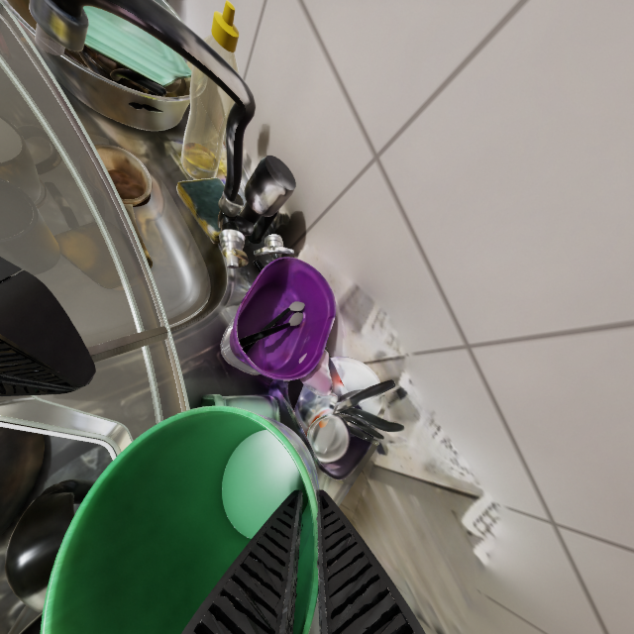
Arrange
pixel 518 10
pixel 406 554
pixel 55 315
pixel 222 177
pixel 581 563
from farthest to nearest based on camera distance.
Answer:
pixel 406 554, pixel 222 177, pixel 581 563, pixel 518 10, pixel 55 315

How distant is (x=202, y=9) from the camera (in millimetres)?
365

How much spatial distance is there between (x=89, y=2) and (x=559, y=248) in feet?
1.306

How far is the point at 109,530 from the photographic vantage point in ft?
0.295

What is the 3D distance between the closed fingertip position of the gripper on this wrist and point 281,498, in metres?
0.091

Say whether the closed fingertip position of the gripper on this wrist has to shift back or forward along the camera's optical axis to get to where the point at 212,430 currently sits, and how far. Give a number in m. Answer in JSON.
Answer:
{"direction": "forward", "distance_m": 0.040}

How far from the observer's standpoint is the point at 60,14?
0.451 ft

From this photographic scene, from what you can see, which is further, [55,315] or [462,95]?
[462,95]

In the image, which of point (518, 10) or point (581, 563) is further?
point (581, 563)

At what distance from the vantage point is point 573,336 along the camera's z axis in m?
0.207

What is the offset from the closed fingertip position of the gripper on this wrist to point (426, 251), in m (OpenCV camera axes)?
(0.142, -0.161, 0.175)

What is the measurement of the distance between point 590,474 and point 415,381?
0.196 meters

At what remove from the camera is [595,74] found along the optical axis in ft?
0.494

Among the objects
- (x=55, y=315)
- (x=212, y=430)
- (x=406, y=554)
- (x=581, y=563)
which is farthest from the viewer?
(x=406, y=554)

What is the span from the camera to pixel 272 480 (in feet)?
0.535

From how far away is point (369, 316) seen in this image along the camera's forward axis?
1.197 feet

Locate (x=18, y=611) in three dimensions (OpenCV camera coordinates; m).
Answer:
(-0.273, 0.270, 0.193)

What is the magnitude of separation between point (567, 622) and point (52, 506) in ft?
2.273

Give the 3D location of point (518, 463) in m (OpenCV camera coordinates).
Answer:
(0.274, 0.199, 0.286)

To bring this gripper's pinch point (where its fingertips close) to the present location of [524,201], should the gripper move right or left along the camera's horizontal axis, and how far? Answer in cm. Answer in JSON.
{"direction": "right", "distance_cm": 19.6}

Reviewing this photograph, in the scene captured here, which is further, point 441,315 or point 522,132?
point 441,315

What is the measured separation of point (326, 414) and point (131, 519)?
28.1 centimetres

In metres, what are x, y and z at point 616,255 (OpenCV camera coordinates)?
(0.245, -0.051, 0.172)

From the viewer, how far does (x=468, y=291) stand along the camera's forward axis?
0.829 ft

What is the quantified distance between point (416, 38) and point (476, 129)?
0.108 meters

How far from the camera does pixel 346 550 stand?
0.069 m

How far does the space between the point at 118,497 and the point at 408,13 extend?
16.67 inches
